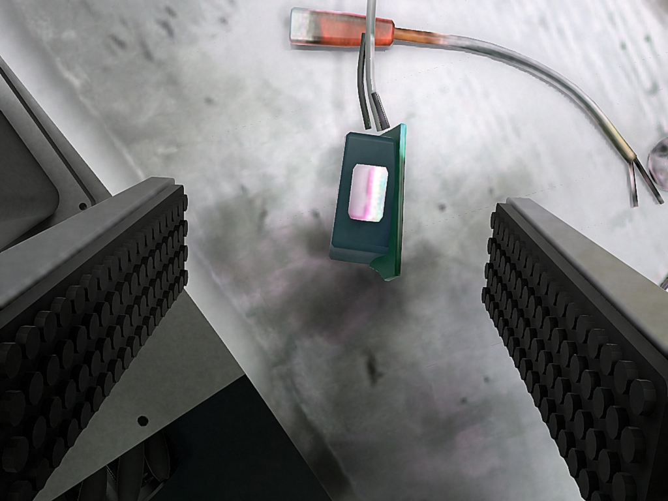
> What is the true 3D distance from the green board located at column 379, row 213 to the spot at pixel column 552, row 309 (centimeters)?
6
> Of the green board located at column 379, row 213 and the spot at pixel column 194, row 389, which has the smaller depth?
green board located at column 379, row 213
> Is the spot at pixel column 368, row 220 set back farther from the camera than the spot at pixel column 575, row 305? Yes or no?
Yes.
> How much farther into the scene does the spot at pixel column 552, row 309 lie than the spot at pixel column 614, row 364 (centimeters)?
2
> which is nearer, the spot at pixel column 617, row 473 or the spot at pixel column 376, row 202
spot at pixel column 617, row 473
